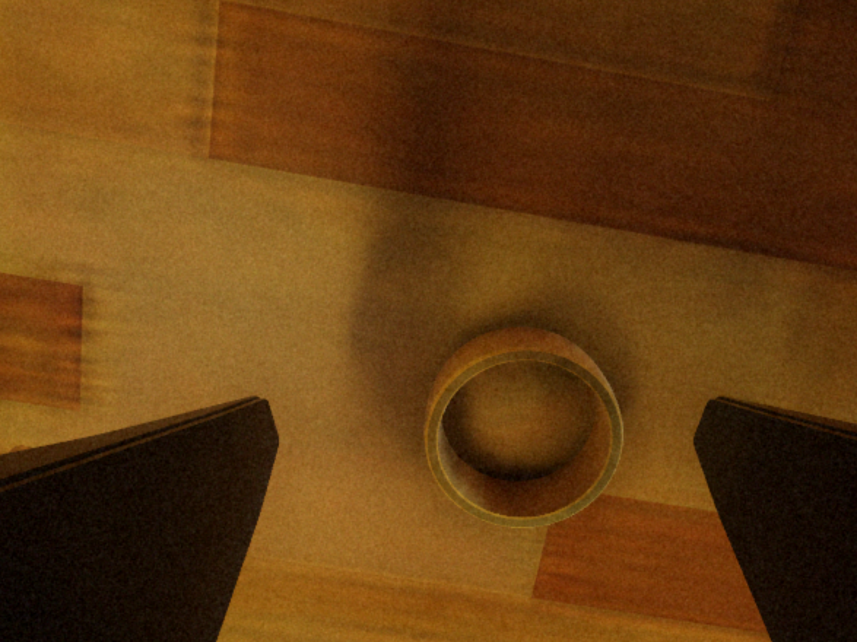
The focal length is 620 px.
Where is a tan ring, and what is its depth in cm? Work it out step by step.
Position in the image: (467, 482)
Edges: (523, 326), (523, 527)
Span in the image = 527 - 326 = 201 px
True span ~ 4.1 cm
Depth = focal length * true span / span in the image = 620 * 4.1 / 201 = 12.6 cm
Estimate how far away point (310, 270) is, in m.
0.13
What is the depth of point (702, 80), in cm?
11.9
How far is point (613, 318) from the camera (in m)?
0.13
